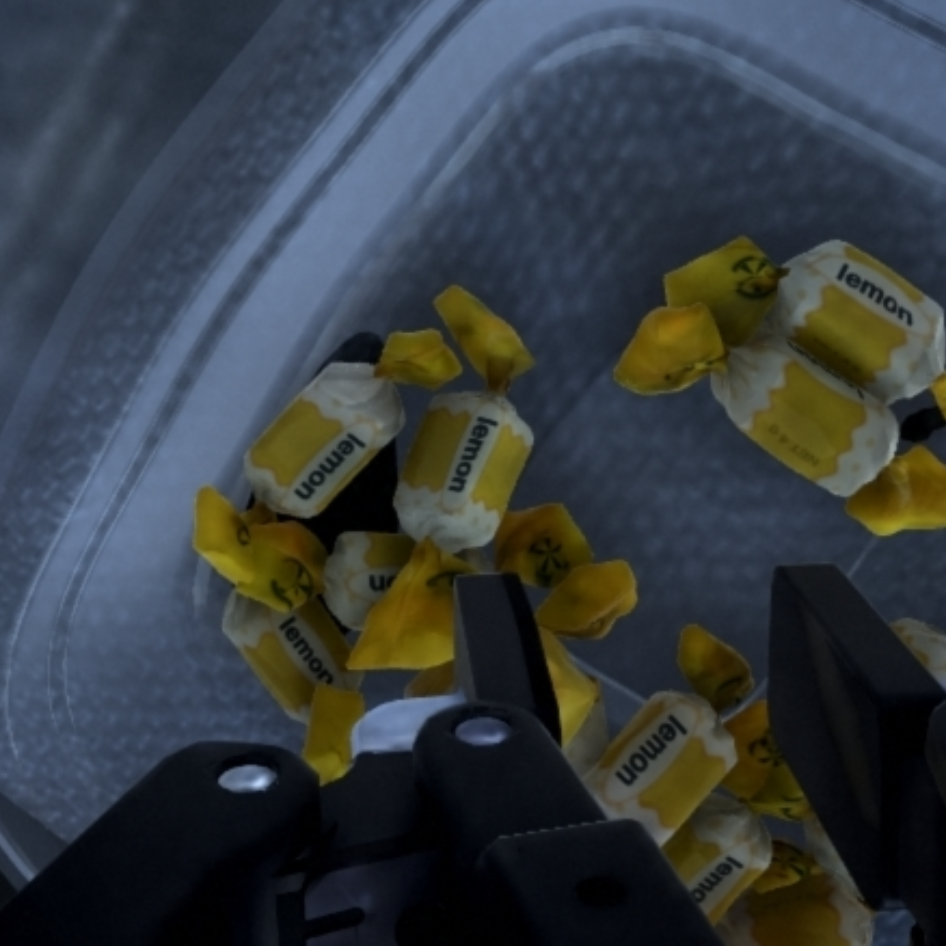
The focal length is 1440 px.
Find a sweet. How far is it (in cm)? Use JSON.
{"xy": [906, 487], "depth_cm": 20.9}
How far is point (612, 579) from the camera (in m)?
0.21
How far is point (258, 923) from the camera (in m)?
0.11
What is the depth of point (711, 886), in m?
0.22
